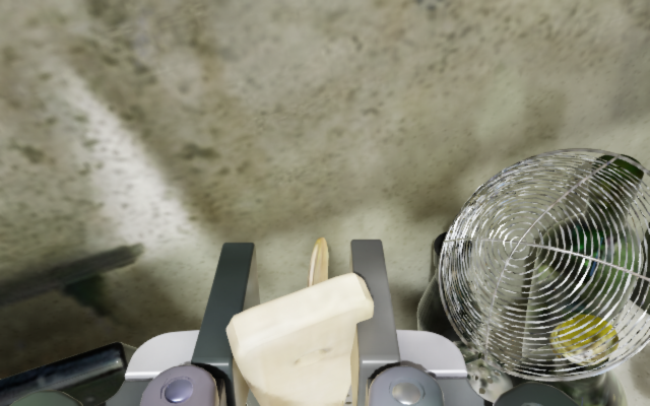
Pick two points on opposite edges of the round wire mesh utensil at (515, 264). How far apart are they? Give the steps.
True size ≈ 12.3 cm
Endpoints: (438, 264), (646, 264)
Size in pixels = 646 - 438 = 208 px
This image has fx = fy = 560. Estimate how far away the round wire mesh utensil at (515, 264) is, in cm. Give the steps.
Distance from the camera = focal length · true size / size in pixels = 560 · 12.3 / 208 = 33.1 cm
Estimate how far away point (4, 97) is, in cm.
27.3
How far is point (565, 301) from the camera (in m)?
0.447
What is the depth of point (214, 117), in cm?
31.4
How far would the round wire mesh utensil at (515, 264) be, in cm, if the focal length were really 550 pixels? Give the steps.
Distance from the camera = focal length · true size / size in pixels = 550 · 12.3 / 208 = 32.5 cm
